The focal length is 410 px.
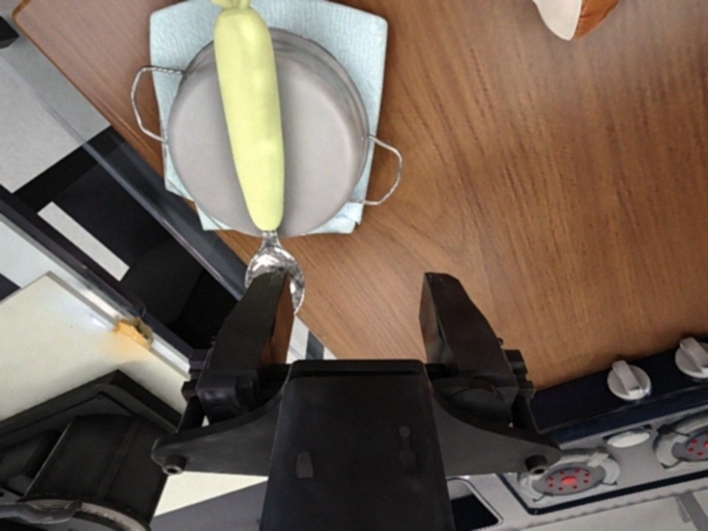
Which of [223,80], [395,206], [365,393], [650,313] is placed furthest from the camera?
[650,313]

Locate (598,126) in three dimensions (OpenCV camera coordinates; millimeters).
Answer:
(130, -74, 217)

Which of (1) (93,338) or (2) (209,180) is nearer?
(2) (209,180)

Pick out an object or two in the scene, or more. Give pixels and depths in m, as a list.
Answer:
- green-handled utensil [262,111]: 0.157 m

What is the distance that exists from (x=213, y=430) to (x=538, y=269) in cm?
24.0

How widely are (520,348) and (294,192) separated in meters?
0.227

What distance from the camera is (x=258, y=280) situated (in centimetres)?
14.4

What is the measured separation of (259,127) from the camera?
160mm

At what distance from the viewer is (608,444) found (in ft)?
1.084

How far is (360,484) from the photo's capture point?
65 mm

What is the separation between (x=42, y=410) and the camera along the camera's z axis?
1.049ft

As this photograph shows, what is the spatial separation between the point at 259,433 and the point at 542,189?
0.212 meters

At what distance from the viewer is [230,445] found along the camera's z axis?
0.100 m

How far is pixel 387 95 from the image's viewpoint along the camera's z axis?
20.7cm

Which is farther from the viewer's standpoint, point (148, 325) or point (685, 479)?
point (685, 479)

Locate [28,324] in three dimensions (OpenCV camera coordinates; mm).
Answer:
(-239, 44, 300)

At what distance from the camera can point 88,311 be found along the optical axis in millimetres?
292

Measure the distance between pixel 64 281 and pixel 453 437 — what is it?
0.290 metres
